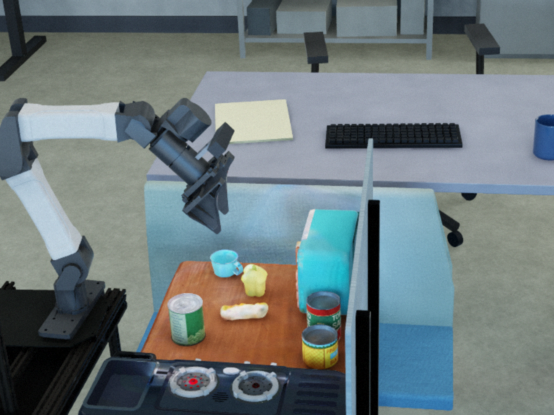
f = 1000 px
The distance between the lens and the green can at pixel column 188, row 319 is 6.3 feet.
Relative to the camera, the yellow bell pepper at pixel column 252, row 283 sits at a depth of 6.8 feet.
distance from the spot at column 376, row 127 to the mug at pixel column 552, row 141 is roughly 1.6 feet
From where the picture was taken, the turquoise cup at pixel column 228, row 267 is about 7.1 feet away.
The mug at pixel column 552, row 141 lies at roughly 8.2 feet from the camera.
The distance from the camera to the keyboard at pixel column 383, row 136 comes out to 8.7 feet.
